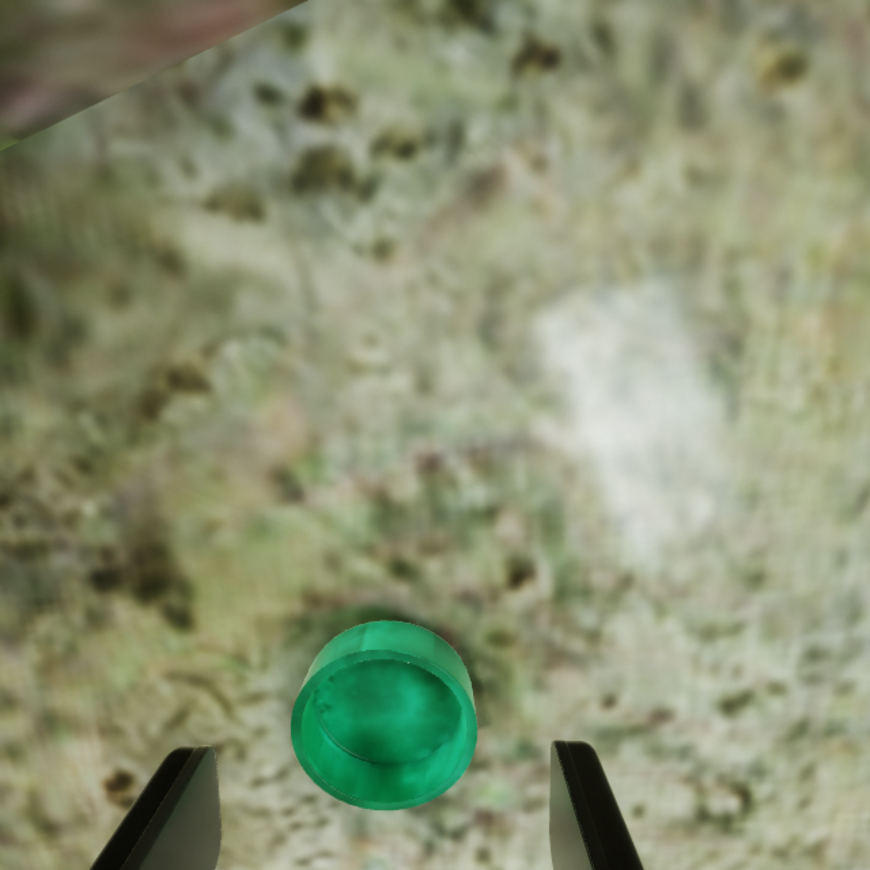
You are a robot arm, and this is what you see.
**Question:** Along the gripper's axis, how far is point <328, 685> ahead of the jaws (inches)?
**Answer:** 0.5 in.

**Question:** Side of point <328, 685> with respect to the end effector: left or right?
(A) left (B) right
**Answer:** A

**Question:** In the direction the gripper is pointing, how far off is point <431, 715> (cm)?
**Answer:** 1.3 cm.

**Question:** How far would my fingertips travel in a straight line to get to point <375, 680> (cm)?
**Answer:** 1.5 cm.

